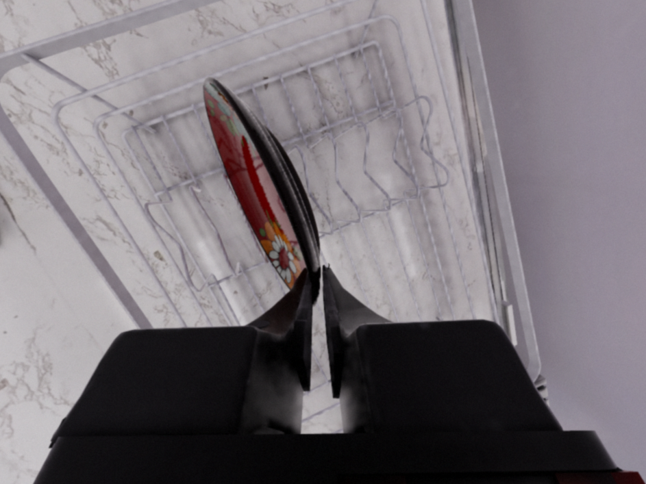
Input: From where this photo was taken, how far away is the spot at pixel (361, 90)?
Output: Close to 0.264 metres.
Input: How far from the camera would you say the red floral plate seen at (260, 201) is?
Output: I'd estimate 0.210 metres.
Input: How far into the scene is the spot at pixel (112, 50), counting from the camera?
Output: The camera is 0.219 metres from the spot at pixel (112, 50).
